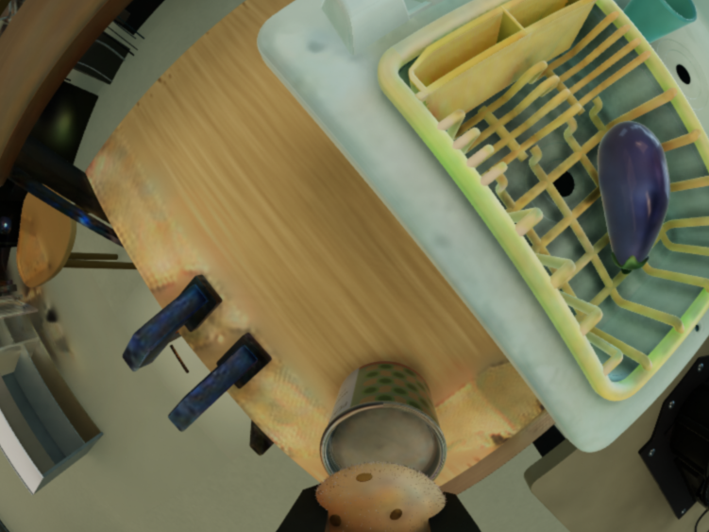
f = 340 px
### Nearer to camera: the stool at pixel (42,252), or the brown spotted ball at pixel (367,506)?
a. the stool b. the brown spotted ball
b

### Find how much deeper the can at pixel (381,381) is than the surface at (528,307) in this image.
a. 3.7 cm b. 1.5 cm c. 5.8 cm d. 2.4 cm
c

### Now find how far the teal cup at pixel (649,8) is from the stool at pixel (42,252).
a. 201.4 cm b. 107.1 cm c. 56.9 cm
b

